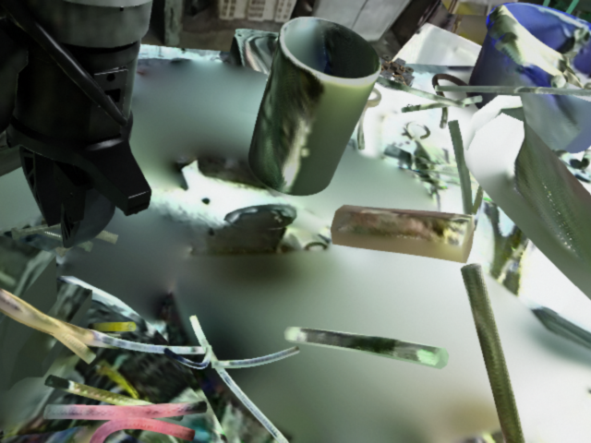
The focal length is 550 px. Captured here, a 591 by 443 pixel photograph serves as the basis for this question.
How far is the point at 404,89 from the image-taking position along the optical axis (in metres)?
0.513

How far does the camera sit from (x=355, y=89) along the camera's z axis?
435 millimetres

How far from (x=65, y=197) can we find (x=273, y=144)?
0.211 meters

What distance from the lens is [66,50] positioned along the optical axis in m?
0.257

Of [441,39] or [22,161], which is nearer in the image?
[22,161]

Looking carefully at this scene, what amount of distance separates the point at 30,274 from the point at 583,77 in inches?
29.52

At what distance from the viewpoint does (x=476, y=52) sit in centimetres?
197.7

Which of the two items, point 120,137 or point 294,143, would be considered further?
point 294,143

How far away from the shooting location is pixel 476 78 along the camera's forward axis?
70.5 centimetres

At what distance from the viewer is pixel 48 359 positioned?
0.310 metres

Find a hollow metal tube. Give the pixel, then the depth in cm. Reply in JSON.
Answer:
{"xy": [293, 130], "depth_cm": 46.6}

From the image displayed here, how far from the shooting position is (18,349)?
297mm

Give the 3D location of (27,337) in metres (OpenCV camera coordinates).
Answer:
(-0.152, 0.065, 0.303)

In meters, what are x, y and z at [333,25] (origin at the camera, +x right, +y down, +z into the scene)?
(0.033, -0.171, 0.479)

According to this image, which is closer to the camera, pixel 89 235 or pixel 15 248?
pixel 15 248

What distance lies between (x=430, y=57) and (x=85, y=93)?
6.389 feet

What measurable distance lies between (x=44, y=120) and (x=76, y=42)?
5.2 cm

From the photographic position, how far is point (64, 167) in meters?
0.313
